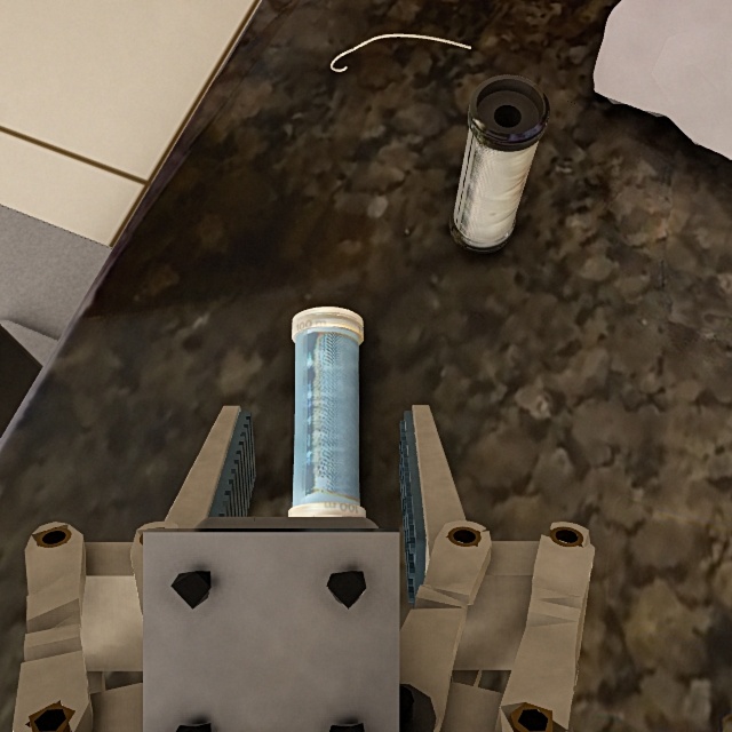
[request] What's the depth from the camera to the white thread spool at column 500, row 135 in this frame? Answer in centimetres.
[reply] 20.7 cm
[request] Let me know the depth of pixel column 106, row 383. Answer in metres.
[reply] 0.246 m
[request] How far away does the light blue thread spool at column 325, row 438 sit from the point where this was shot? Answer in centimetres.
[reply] 22.0 cm
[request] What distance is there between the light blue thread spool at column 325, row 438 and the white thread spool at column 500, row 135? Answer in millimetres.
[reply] 89 mm
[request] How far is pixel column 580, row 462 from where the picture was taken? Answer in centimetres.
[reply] 23.8 cm
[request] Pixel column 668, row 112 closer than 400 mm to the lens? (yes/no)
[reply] yes
